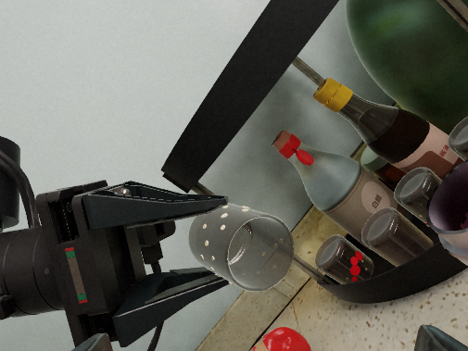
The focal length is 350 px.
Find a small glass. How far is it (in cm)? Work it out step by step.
Location: (222, 250)
Opposite edges: (228, 280), (253, 209)
Size in the image = √((253 - 228)² + (280 - 209)²) = 75 px
Real size ≈ 4.1 cm
Depth = focal length · real size / size in the image = 350 · 4.1 / 75 = 19.1 cm
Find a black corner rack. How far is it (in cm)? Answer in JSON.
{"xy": [289, 25], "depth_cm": 30.7}
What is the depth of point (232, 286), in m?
0.666
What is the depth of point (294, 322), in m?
0.608
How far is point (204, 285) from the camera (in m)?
0.222
